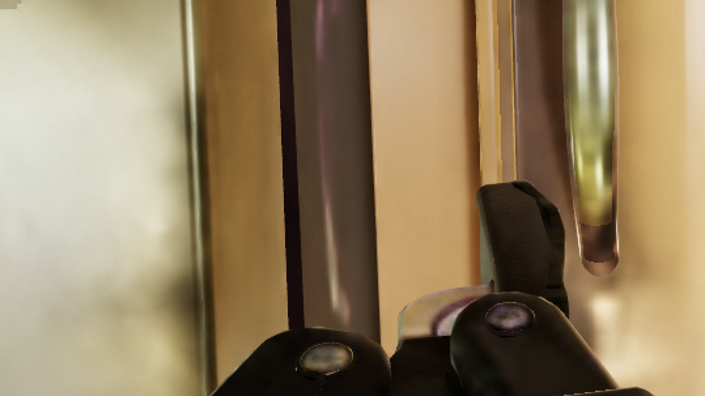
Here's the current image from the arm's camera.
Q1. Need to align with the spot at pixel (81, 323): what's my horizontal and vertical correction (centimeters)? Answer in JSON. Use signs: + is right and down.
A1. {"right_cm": -9.2, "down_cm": 2.7}

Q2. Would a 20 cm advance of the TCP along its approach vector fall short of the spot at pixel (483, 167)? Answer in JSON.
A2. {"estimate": false}

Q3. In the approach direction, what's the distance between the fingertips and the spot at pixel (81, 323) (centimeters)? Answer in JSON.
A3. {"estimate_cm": 2.9}

